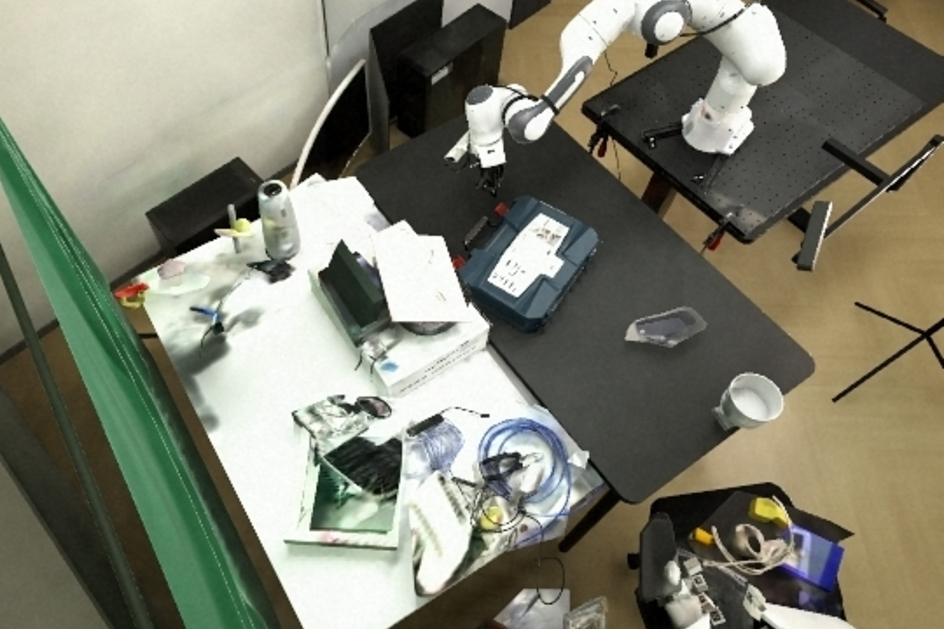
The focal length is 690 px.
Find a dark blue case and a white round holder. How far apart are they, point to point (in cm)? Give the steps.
Dark blue case: pixel (514, 268), depth ≈ 191.9 cm
White round holder: pixel (747, 393), depth ≈ 172.6 cm
Gap across the image ≈ 63.4 cm
Depth gap = 191.9 − 172.6 = 19.3 cm
Straight-line distance = √(gap across the image² + depth gap²) = √(63.4² + 19.3²) = 66.3 cm
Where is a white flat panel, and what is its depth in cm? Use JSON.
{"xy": [404, 257], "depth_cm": 183.0}
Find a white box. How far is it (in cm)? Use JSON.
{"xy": [422, 355], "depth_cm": 178.4}
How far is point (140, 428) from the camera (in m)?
1.30
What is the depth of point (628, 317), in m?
1.94
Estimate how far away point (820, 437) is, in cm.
251.4
